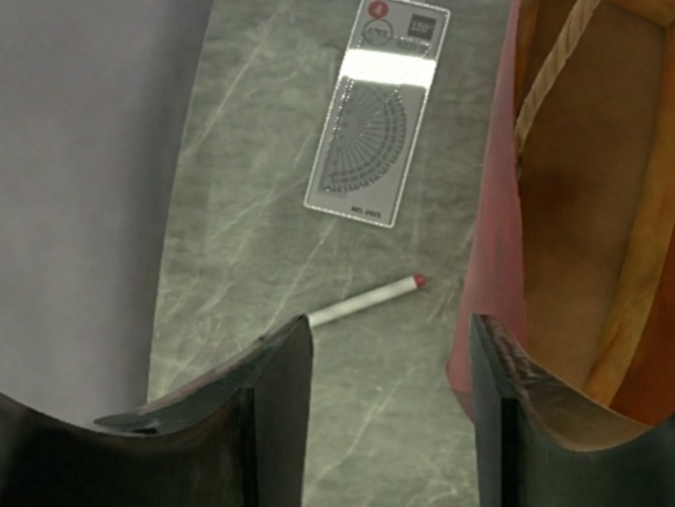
What is the distance between the camera and the white marker at (394, 288)? Reply in plain English. Looks like 42.5 centimeters.
How far from pixel (316, 66) is the white marker at (394, 288)? Reply in plain English. It comes to 18.1 centimeters.
Pixel (316, 66) — depth? Reply in plain English. Its depth is about 43.9 centimeters.
Where along the depth axis is pixel (30, 86), counting from the camera? Reply in plain English. I'd estimate 31.4 centimeters.
How far does pixel (394, 288) sit from pixel (30, 86)? Reply in plain English. roughly 28.5 centimeters
Which one is deeper in the image, pixel (528, 151) or pixel (493, 394)? Reply in plain English. pixel (528, 151)
Give me the depth of pixel (394, 288). Reply in plain English. Approximately 42.5 centimeters.
Tell me how far into the scene pixel (148, 38) sits, measured from the camera. Reply in plain English. It's roughly 45.0 centimeters from the lens.
